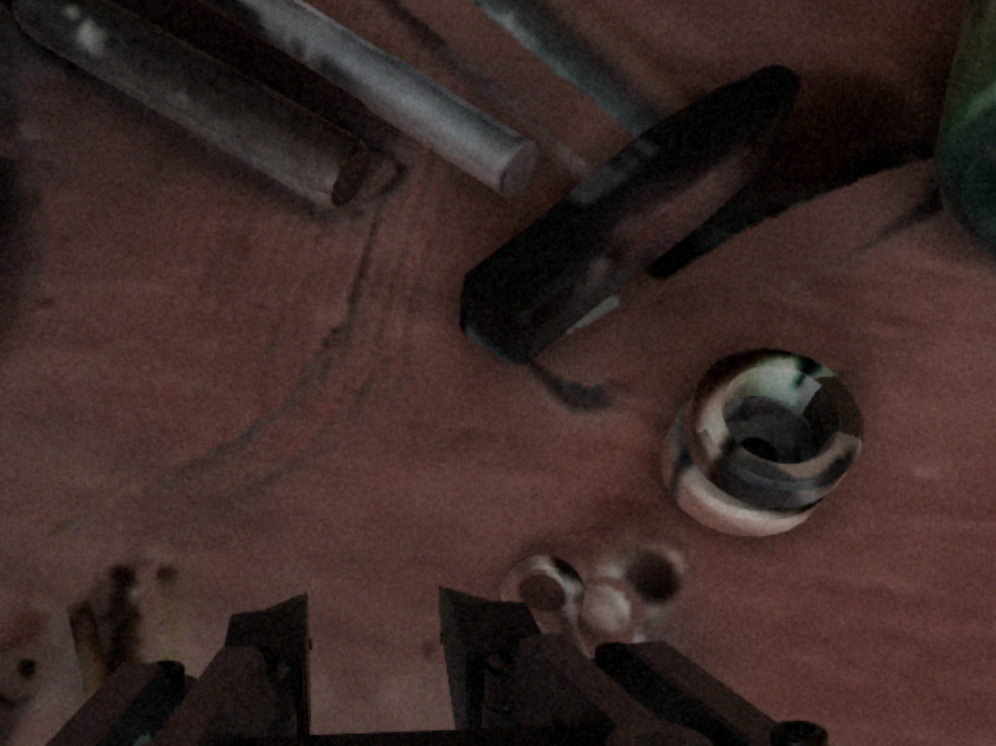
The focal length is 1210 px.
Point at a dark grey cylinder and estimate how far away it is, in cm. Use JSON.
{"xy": [264, 119], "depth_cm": 31.8}
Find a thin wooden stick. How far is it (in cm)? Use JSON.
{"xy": [87, 634], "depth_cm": 26.9}
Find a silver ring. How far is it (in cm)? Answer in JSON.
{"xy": [700, 492], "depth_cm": 27.6}
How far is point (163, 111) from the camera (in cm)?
33.4
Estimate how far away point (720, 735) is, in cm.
13.1
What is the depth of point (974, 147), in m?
0.29
